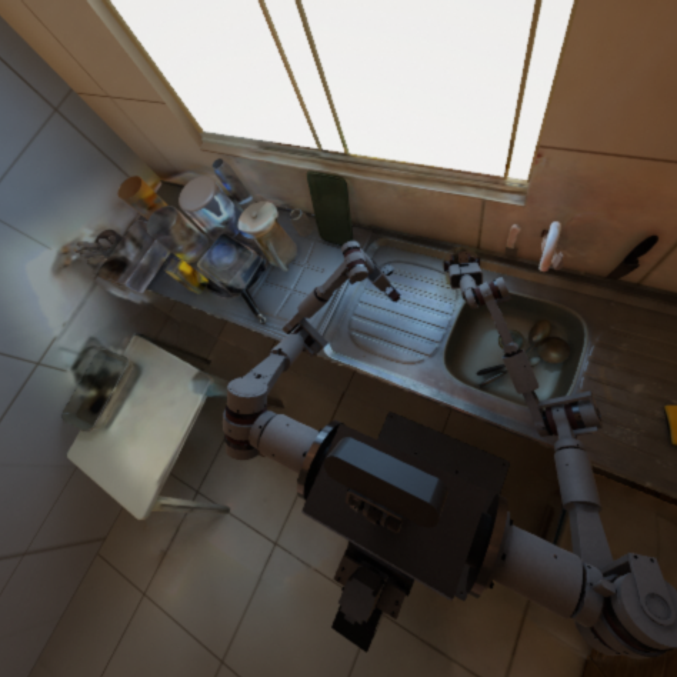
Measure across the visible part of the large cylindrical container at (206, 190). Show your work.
True size ≈ 17.5 cm
Opposite edges: (197, 224), (226, 194)
Size in the image = √((226 − 197)² + (224 − 194)²) = 42 px
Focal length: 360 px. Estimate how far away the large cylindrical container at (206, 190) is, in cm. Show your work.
Distance from the camera = focal length × true size / size in the image = 360 × 17.5 / 42 = 150.0 cm
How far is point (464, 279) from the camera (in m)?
0.948
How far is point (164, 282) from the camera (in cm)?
160.4
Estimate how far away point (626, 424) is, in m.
0.972
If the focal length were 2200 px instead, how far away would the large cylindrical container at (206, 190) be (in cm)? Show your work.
Distance from the camera = focal length × true size / size in the image = 2200 × 17.5 / 42 = 916.7 cm
